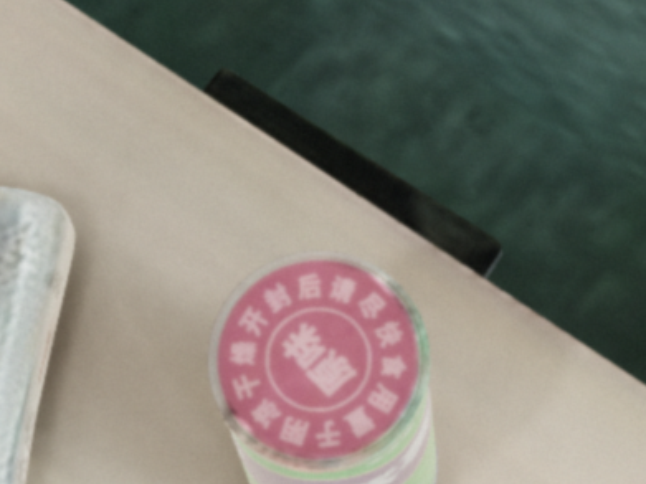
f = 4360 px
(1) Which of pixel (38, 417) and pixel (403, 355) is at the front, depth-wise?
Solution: pixel (403, 355)
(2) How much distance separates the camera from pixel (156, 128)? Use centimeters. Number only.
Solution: 158
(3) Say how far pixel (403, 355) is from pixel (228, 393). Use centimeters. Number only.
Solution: 6
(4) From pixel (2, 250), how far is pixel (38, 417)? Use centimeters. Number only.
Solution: 8
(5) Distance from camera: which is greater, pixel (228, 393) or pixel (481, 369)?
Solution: pixel (481, 369)
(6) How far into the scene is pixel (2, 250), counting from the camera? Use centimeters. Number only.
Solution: 151
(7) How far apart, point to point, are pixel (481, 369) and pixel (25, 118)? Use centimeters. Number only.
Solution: 19
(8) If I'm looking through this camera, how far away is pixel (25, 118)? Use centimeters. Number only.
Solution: 158
